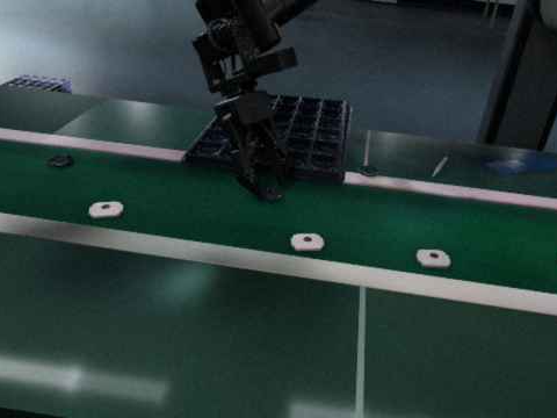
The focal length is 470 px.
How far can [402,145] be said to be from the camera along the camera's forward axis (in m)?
1.06

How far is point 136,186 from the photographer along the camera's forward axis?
85.3 centimetres

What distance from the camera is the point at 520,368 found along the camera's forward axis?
1.744 feet

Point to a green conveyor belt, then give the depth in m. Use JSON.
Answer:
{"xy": [407, 216], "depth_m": 0.809}

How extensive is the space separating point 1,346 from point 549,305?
0.68 metres

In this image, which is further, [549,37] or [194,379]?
[549,37]

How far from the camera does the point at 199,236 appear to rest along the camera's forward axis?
2.407 feet

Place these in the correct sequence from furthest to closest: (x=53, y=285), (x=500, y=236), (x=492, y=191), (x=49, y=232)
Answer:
(x=492, y=191) → (x=500, y=236) → (x=49, y=232) → (x=53, y=285)

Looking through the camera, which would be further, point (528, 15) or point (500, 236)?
point (528, 15)

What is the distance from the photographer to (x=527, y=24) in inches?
38.89

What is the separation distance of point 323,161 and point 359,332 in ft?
1.47

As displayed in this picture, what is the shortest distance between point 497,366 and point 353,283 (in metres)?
0.21

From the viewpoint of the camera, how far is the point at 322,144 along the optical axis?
3.332ft

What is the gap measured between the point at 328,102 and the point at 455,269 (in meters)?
0.69

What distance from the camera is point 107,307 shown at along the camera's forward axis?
595 millimetres

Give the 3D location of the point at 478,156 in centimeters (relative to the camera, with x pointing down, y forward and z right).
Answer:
(-12.0, 103.4, 45.5)

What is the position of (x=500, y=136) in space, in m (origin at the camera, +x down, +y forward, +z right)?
(-0.180, 1.123, 0.551)

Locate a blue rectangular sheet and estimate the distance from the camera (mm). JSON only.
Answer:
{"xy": [505, 166], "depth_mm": 986}

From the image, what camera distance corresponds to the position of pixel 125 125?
3.504ft

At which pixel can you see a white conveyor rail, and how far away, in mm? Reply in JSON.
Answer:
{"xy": [355, 180], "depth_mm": 901}
